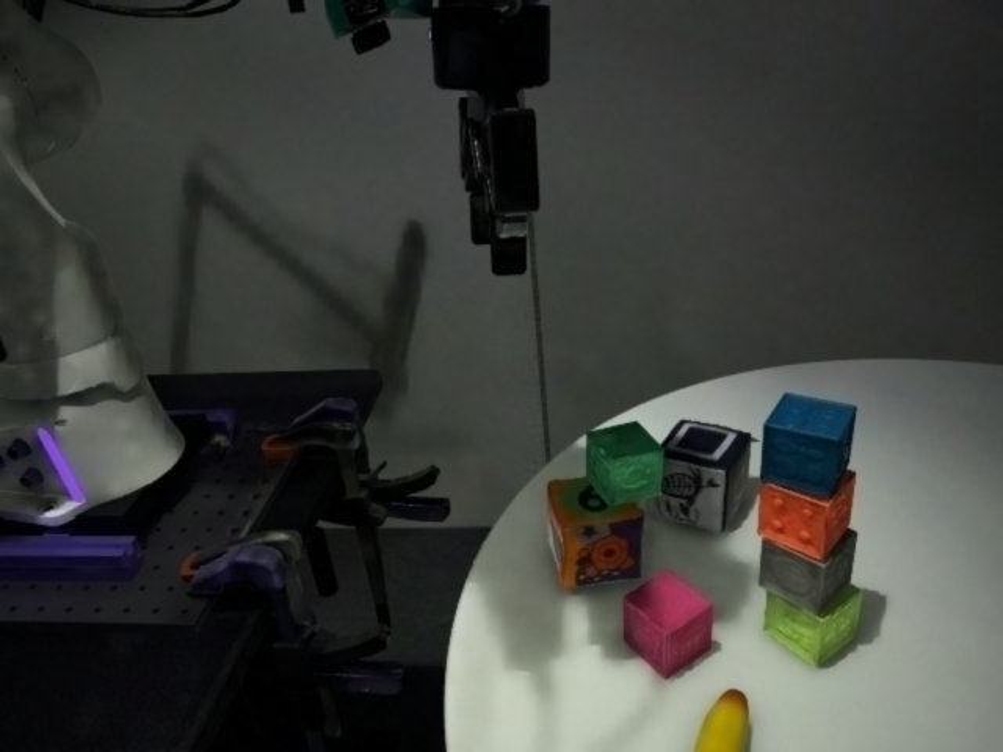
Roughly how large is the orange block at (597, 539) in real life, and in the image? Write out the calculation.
Actual span ≈ 8.9 cm
Endpoints: (592, 487), (602, 582)
Span in pixels = √((602 - 592)² + (582 - 487)²) = 96 px
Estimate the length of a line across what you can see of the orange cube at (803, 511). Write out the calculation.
Actual span ≈ 7.6 cm
Endpoints: (758, 509), (850, 515)
Span in pixels = √((850 - 758)² + (515 - 509)²) = 92 px
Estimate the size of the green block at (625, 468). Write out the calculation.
Actual span ≈ 7.4 cm
Endpoints: (617, 424), (632, 501)
Span in pixels = √((632 - 617)² + (501 - 424)²) = 78 px
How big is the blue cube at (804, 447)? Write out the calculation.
Actual span ≈ 7.3 cm
Endpoints: (797, 490), (814, 398)
Span in pixels = √((814 - 797)² + (490 - 398)²) = 94 px
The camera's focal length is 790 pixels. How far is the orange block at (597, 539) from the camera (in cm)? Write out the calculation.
Depth = focal length · actual span / span in pixels = 790 · 8.9 / 96 = 73.2 cm
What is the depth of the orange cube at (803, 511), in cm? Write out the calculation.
Depth = focal length · actual span / span in pixels = 790 · 7.6 / 92 = 65.3 cm
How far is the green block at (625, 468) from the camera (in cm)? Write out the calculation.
Depth = focal length · actual span / span in pixels = 790 · 7.4 / 78 = 74.9 cm
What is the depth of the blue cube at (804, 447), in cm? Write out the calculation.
Depth = focal length · actual span / span in pixels = 790 · 7.3 / 94 = 61.4 cm
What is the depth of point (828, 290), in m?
1.60
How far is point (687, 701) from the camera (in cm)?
63.5
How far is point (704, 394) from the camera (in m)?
1.05
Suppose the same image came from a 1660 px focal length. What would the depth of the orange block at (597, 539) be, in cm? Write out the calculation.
Depth = focal length · actual span / span in pixels = 1660 · 8.9 / 96 = 153.9 cm
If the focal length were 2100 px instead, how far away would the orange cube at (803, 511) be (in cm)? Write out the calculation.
Depth = focal length · actual span / span in pixels = 2100 · 7.6 / 92 = 173.5 cm
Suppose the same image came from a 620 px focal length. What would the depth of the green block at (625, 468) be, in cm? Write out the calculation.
Depth = focal length · actual span / span in pixels = 620 · 7.4 / 78 = 58.8 cm
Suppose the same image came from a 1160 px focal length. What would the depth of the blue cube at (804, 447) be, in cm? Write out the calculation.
Depth = focal length · actual span / span in pixels = 1160 · 7.3 / 94 = 90.1 cm
